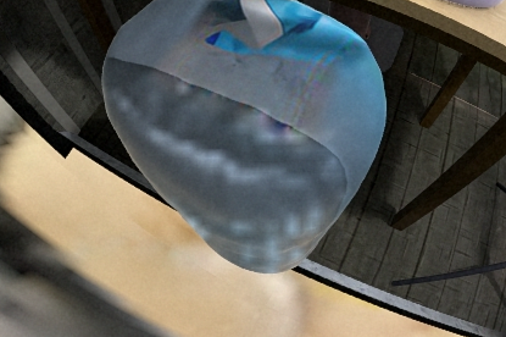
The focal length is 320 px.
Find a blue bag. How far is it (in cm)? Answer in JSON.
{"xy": [290, 90], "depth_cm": 25.0}
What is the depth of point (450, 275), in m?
0.682
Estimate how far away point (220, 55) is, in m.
0.266
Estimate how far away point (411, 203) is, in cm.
78.6
